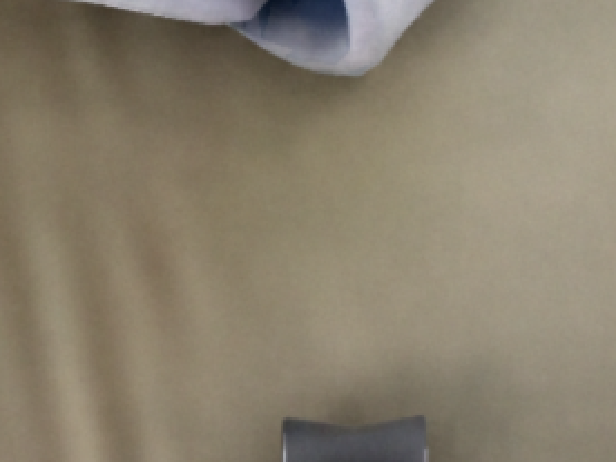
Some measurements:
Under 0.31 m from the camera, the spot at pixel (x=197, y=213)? Yes
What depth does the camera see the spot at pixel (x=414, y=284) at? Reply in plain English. Roughly 0.133 m.
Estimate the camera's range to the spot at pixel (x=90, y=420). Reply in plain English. Somewhere near 0.129 m.
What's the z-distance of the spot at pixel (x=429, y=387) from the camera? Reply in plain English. I'd say 0.129 m.
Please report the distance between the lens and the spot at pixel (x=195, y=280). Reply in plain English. It's about 0.133 m away.
